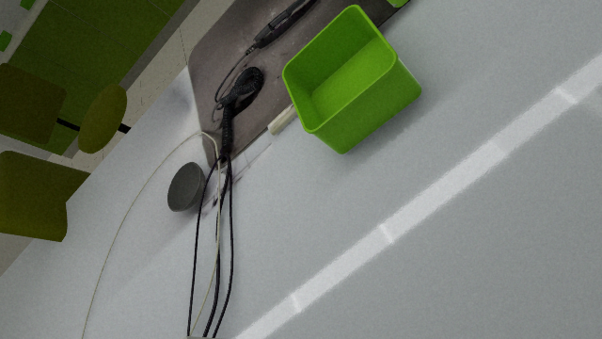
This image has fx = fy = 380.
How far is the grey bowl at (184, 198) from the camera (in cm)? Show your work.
Actual span ~ 8.8 cm
Edge pixels: (180, 211), (193, 162)
Span in the image = sqrt((193 - 180)**2 + (211 - 162)**2) = 51 px
Distance = focal length * actual span / span in the image = 380 * 8.8 / 51 = 65.6 cm
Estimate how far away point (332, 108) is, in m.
0.524
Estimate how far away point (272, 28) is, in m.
0.657
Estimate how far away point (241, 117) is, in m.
0.661
